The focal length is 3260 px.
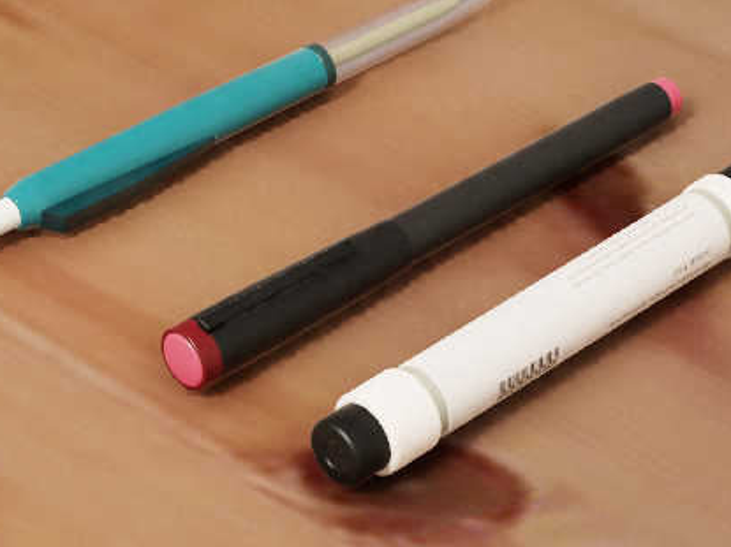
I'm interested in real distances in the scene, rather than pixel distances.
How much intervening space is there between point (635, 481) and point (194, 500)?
0.082 m

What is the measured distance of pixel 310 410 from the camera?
621mm

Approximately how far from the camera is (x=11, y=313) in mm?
644

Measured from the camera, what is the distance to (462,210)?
0.656 metres

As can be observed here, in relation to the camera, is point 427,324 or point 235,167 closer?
point 427,324

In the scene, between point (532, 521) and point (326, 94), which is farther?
point (326, 94)

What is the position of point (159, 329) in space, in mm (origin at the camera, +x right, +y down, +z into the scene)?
(-40, 11, 640)

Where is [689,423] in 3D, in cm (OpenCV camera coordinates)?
(6.1, 2.8, 61.8)

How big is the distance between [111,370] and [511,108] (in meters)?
0.121

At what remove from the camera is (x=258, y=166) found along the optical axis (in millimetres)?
685

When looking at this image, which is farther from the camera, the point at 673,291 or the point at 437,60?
the point at 437,60

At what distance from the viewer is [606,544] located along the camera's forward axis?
1.939 ft

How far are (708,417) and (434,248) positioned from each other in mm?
69

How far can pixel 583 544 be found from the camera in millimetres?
591

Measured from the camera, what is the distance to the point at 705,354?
0.635m

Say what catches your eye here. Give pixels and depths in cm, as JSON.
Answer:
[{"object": "teal pen", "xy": [76, 183], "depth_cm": 66.4}, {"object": "black pen", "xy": [256, 312], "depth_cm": 62.4}, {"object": "white marker", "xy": [545, 338], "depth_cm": 61.8}]

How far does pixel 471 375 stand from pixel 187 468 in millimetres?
56

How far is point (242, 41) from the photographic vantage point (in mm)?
723
